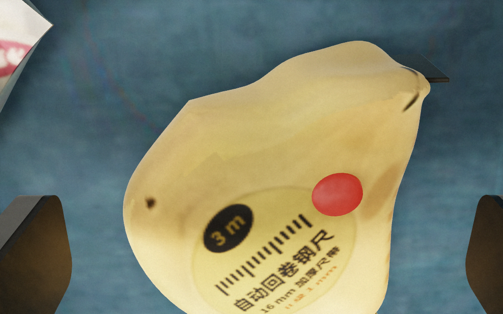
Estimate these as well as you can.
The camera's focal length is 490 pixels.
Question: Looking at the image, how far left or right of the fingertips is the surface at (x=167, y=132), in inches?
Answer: left by 0.9 in

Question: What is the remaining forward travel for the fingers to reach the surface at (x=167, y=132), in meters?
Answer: approximately 0.012 m

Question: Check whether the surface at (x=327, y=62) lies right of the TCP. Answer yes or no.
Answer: yes

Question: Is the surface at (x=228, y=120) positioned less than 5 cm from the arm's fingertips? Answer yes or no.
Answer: yes

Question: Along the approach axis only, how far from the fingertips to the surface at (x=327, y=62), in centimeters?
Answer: approximately 2.1 cm

